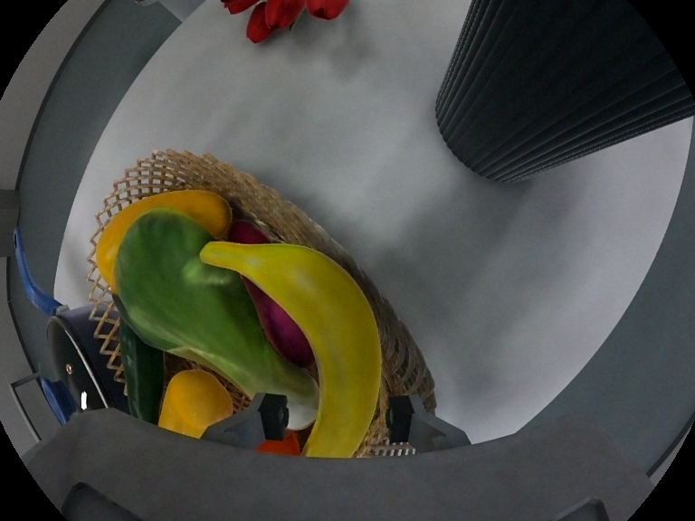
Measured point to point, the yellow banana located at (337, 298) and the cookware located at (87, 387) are 0.259 m apart.
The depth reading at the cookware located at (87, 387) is 0.138 m.
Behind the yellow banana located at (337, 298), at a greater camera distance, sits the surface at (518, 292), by 0.061 m.
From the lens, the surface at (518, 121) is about 0.086 m away.
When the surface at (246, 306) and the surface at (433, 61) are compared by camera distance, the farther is the surface at (433, 61).
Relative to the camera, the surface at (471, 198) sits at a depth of 0.173 m.
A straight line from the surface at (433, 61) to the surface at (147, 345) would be 0.329 m long.
